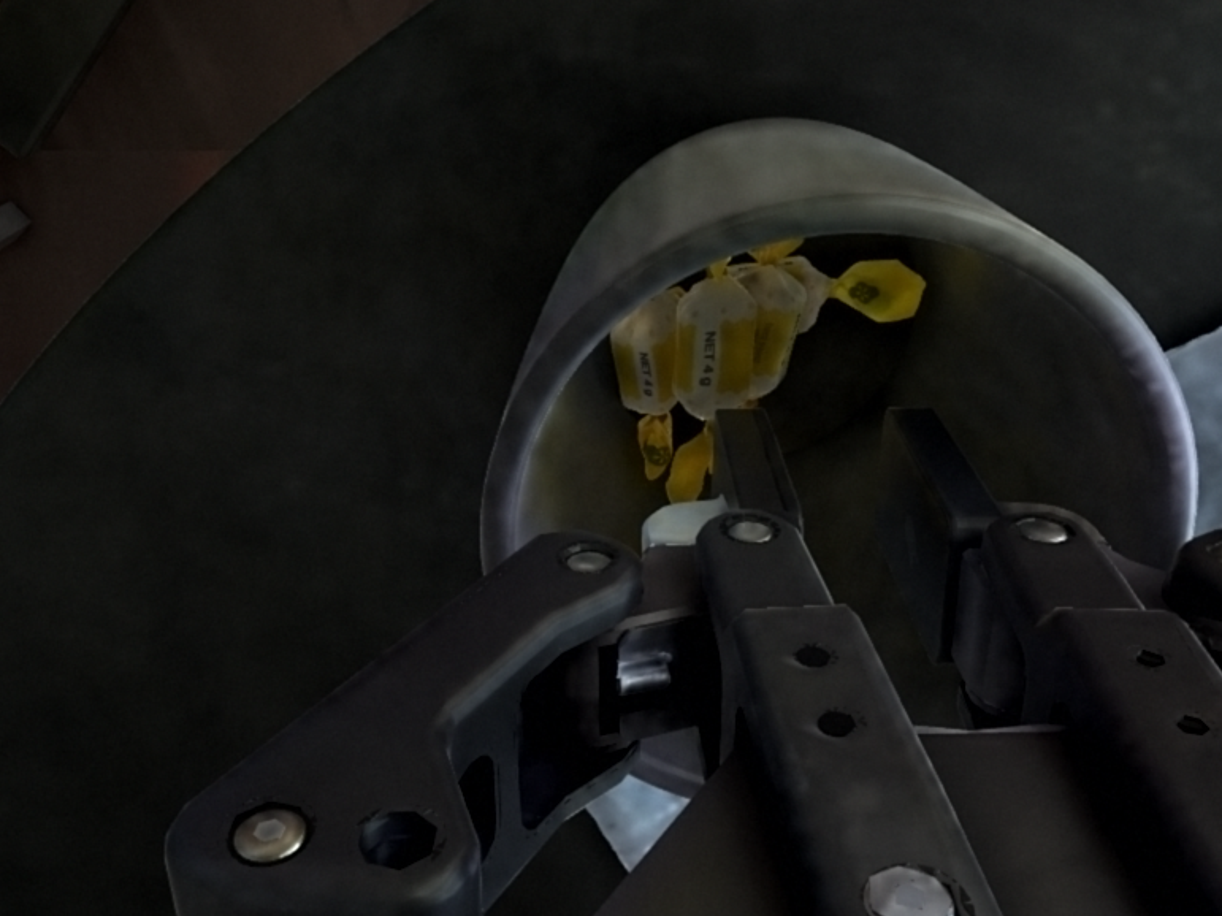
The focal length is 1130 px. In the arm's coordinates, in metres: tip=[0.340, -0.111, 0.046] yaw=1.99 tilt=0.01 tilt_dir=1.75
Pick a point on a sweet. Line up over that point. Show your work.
Sweet: at (859, 287)
Going straight down, the gripper lands at: (775, 366)
Offset right in the image: about 0.017 m
Offset up in the image: about 0.012 m
Image right, in the arm's axes = (cos(yaw), sin(yaw)) = (cos(1.99), sin(1.99)) = (-0.407, 0.913)
Image up, in the arm's axes = (-sin(yaw), cos(yaw)) = (-0.913, -0.407)
Move = offset right * image right + offset up * image up = 0.017 * (-0.407, 0.913) + 0.012 * (-0.913, -0.407) = (-0.018, 0.011) m
Target = tip + move = (0.340, -0.111) + (-0.018, 0.011) = (0.322, -0.100) m
Length of the move = sqrt((-0.018)^2 + 0.011^2) = 0.021 m
Lined up to begin with (within 0.02 m)? 0.021 >= 0.02, so no
